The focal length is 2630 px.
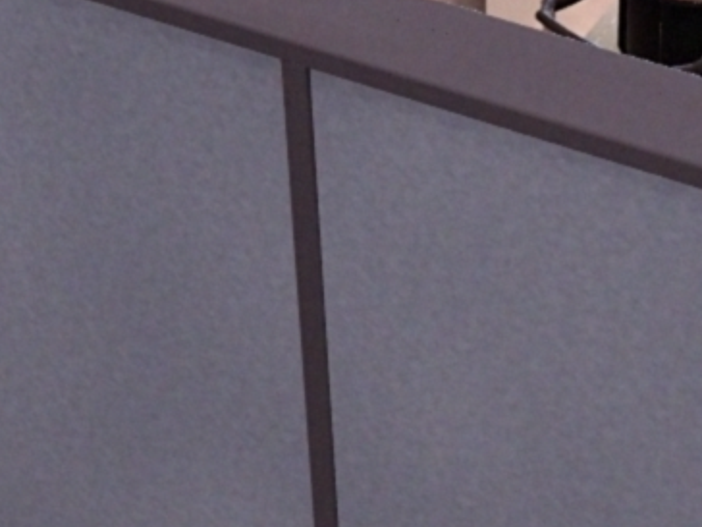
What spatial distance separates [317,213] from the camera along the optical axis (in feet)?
4.195

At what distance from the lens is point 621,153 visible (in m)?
1.152

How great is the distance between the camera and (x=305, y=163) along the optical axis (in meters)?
1.261

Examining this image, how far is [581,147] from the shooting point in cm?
116.2

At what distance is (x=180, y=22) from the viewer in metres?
1.249

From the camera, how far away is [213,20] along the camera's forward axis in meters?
1.237

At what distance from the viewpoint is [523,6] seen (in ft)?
6.265

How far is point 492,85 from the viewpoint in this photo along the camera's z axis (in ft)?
3.884
